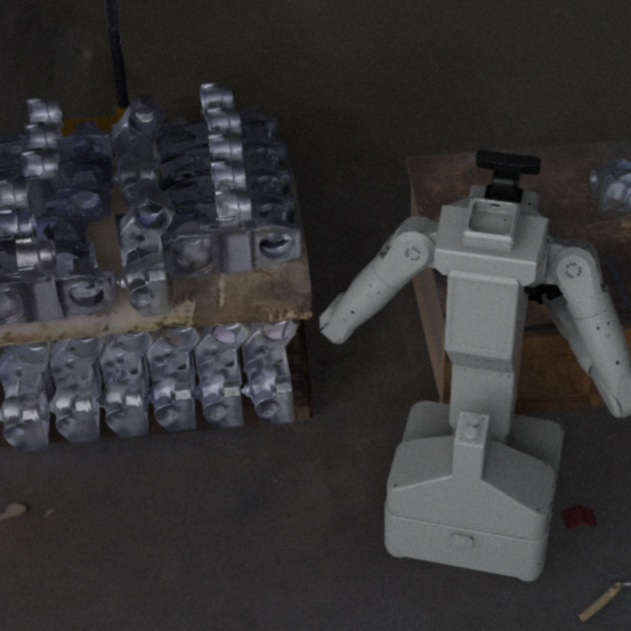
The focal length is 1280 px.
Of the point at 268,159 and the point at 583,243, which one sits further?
the point at 268,159

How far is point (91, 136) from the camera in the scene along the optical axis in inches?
187.22

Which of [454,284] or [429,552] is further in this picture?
[429,552]

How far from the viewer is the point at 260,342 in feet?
14.18

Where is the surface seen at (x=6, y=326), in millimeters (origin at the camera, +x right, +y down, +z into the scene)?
(-1027, 38, 4236)

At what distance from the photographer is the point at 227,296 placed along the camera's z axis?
14.134ft

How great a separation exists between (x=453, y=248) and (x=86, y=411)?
1558 millimetres

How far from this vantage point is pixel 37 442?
167.51 inches

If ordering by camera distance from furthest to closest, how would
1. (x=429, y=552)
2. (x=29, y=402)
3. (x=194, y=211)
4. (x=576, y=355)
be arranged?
(x=194, y=211) → (x=29, y=402) → (x=429, y=552) → (x=576, y=355)

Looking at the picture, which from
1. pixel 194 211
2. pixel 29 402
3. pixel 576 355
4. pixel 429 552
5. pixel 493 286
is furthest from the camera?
pixel 194 211

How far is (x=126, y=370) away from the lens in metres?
4.36

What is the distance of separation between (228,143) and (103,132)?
0.63m

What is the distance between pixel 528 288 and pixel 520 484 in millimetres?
627

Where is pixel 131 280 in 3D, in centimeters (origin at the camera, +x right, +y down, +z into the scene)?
(-60.3, -11.6, 419.0)

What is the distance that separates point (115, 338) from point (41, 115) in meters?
0.93

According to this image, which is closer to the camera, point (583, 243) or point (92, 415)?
point (583, 243)

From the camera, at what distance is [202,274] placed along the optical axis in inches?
172.47

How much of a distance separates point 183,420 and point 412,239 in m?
1.23

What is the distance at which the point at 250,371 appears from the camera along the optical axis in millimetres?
4350

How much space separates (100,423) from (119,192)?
879 millimetres

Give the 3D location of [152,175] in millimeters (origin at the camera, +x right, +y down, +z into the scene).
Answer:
(-582, -500, 4552)

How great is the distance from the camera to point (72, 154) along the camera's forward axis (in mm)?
4792

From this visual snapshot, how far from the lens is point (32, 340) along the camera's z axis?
13.719ft
